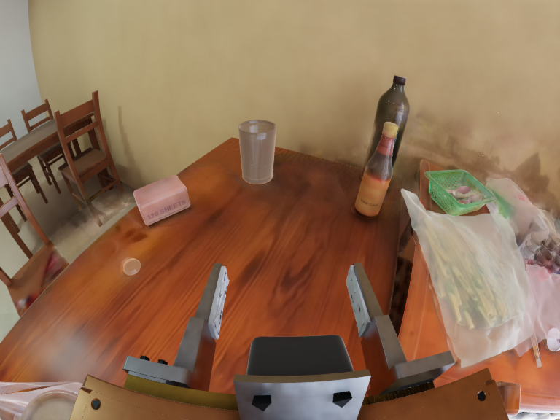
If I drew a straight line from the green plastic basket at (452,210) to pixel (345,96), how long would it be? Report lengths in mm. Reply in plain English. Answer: The real-world distance between the green plastic basket at (452,210) and pixel (345,96) is approximately 487 mm.
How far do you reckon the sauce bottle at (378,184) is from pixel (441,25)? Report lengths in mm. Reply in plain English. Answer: Taking depth into account, the sauce bottle at (378,184) and pixel (441,25) are 522 mm apart.
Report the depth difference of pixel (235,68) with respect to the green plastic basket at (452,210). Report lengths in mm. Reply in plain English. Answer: Pixel (235,68) is more remote from the camera than the green plastic basket at (452,210) by 369 mm.
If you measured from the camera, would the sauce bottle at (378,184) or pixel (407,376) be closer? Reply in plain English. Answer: For the sauce bottle at (378,184) versus pixel (407,376), closer to the camera is pixel (407,376).
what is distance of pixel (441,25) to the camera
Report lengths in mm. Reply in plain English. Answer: Along the camera's viewing axis, pixel (441,25) is 443 mm out.
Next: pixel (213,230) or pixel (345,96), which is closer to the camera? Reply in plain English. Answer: Depth-wise, of pixel (213,230) and pixel (345,96), the nearer is pixel (213,230).
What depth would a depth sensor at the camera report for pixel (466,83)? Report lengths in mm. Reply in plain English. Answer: The photo places pixel (466,83) at a depth of 501 mm.
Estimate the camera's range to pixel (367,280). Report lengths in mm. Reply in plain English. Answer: In camera coordinates, pixel (367,280) has a depth of 120 mm.
